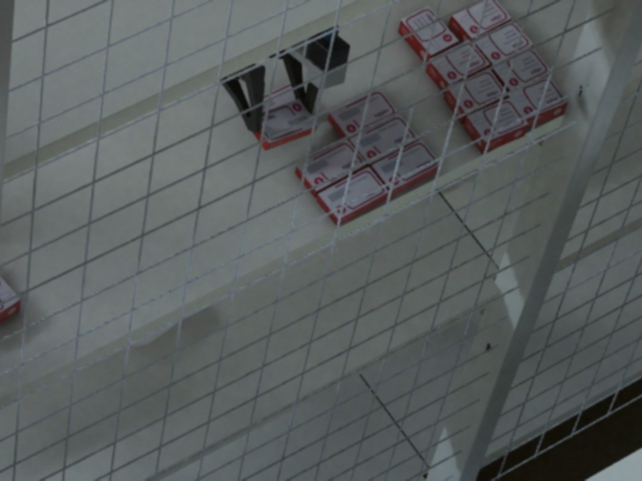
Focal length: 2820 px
the spot at 184,116 compared to the spot at 475,359, nearer	the spot at 184,116
the spot at 450,478 compared to the spot at 139,175, nearer	the spot at 139,175
depth reading for the spot at 265,214	9.4 ft
the spot at 504,278 depth value	10.8 ft
camera depth of the spot at 137,437	10.3 ft
the spot at 137,437 → the spot at 139,175 length	1.2 ft
range the spot at 184,116 to the spot at 265,214	0.5 ft
